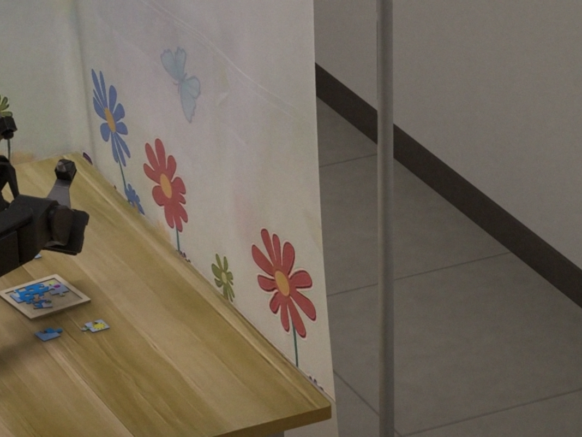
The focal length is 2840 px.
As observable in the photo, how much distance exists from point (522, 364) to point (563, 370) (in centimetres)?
8.6

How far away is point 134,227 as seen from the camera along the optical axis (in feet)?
15.436

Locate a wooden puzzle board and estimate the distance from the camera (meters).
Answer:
(25, 308), 4.444 meters

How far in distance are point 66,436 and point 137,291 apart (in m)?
0.458

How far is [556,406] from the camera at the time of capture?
221.80 inches

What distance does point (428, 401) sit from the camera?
5.659 metres

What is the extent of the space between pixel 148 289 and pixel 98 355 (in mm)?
224

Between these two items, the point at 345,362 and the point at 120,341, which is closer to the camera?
the point at 120,341

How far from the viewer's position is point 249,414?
13.572ft

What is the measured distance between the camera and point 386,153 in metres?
3.939

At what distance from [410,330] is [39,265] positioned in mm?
1505

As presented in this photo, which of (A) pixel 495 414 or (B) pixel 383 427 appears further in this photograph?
(A) pixel 495 414

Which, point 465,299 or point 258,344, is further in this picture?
point 465,299

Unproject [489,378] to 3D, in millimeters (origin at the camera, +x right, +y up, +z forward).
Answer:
(400, -322, 5741)

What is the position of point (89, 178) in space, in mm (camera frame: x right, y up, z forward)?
(-346, 68, 4880)

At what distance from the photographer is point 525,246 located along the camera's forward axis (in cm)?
618.2

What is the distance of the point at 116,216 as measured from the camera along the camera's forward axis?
15.570ft

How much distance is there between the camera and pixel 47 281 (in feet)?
14.851
